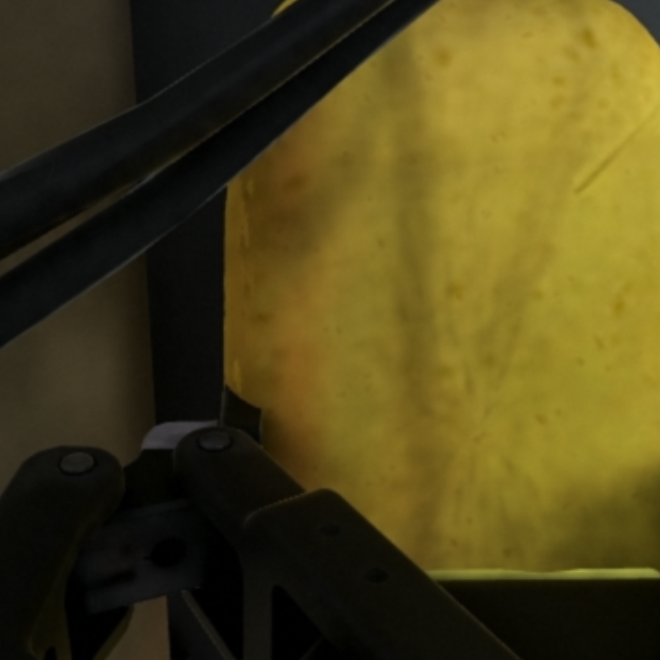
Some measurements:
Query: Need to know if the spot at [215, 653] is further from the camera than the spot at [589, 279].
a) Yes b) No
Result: a
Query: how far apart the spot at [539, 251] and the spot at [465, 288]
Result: 0.012 m.
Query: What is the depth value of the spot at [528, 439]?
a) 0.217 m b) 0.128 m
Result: b
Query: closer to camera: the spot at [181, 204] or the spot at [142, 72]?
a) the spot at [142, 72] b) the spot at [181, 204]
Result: b
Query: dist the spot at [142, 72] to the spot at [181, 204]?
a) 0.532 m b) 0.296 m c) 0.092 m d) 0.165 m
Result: d
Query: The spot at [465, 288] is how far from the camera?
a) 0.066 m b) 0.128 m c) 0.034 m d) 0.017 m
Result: b
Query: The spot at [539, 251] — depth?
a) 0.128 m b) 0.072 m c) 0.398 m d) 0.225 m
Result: a
